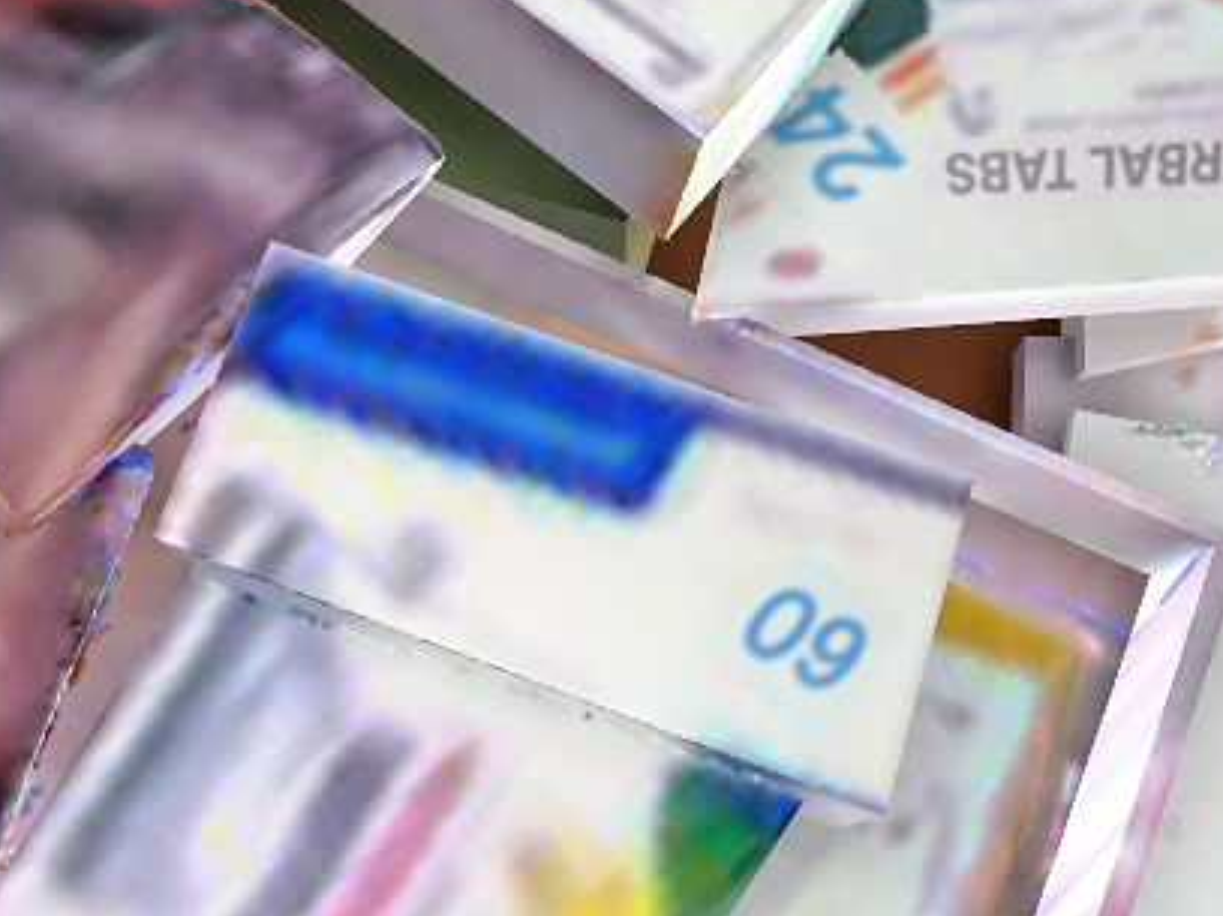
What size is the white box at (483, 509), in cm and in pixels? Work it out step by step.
Physical span ≈ 9.8 cm
Opposite edges: (201, 414), (924, 660)
Span in the image = √((924 - 201)² + (660 - 414)²) = 764 px
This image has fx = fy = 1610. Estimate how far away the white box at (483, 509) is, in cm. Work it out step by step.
Distance = focal length × physical span / span in the image = 1610 × 9.8 / 764 = 20.7 cm
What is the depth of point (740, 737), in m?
0.202
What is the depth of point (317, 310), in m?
0.210
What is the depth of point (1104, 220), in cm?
24.2
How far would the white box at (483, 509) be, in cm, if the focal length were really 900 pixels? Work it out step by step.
Distance = focal length × physical span / span in the image = 900 × 9.8 / 764 = 11.5 cm
